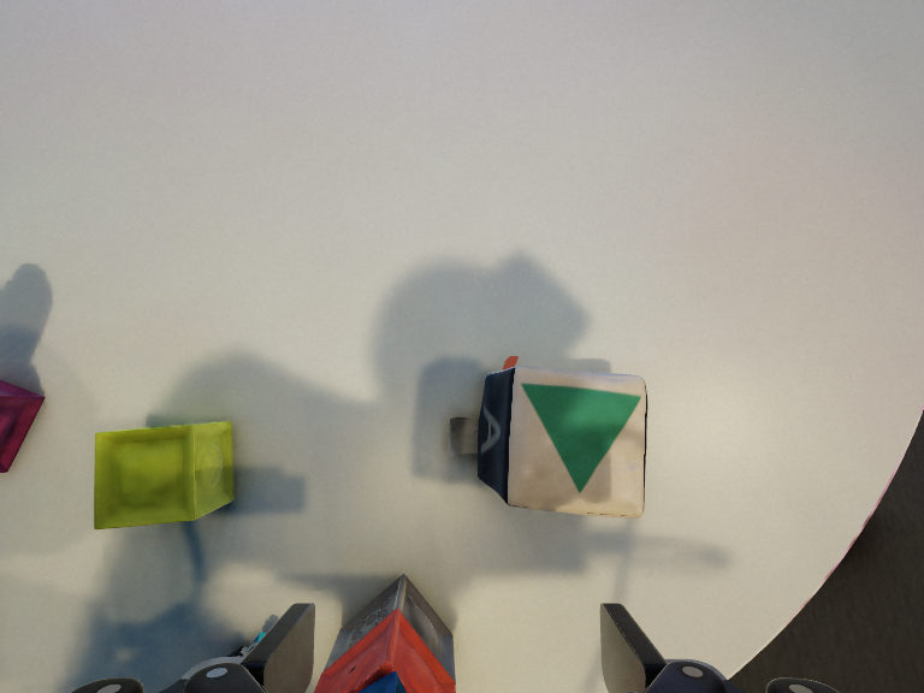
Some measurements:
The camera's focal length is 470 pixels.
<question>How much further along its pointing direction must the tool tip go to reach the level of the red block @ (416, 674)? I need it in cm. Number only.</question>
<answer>8.8</answer>
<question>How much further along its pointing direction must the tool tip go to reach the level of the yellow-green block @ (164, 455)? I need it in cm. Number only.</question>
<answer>11.2</answer>
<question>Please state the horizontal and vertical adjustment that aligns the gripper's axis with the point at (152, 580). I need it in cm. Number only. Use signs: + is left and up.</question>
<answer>20.3, -4.4</answer>
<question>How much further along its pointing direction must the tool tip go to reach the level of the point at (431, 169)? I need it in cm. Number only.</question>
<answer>16.6</answer>
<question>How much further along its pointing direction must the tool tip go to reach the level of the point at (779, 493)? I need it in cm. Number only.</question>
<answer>18.7</answer>
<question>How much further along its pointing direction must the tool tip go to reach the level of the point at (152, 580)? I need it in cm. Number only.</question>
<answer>16.2</answer>
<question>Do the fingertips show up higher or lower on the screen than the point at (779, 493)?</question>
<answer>lower</answer>
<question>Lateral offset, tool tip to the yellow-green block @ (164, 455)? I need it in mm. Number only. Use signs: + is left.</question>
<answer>170</answer>
